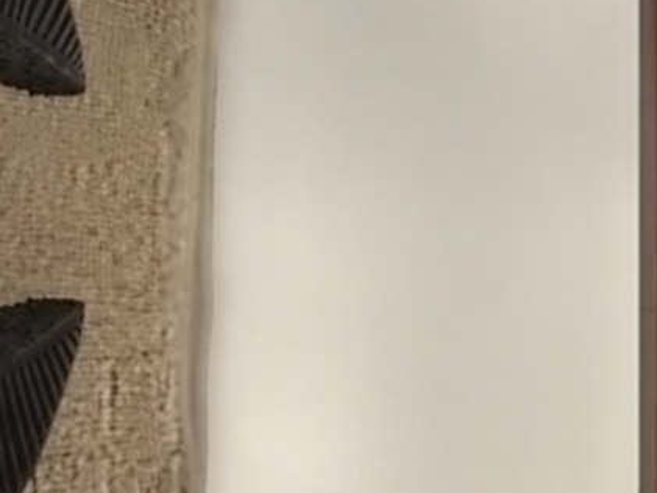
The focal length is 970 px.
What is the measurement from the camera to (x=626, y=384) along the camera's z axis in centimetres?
52.2

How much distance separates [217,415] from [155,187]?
8.5cm

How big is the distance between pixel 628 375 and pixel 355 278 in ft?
0.706

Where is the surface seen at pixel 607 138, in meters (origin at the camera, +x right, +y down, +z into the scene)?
(0.149, -0.058, 0.503)

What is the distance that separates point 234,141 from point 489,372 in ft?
0.568

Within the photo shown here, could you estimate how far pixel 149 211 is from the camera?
1.029ft

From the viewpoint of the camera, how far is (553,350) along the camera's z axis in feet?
1.558

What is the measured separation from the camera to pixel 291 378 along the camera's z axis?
0.365m

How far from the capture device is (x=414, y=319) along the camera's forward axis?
1.339 feet

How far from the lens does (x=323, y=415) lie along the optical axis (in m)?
0.376

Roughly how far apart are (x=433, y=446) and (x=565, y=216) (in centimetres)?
14.0

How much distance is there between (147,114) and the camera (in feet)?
1.020

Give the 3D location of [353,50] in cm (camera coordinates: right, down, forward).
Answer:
(1.0, -7.7, 38.0)

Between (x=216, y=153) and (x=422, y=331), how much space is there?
0.127 metres

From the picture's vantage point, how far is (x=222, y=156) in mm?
341

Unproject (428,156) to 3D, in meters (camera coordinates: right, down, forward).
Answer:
(0.043, -0.038, 0.411)

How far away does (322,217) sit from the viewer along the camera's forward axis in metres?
0.372
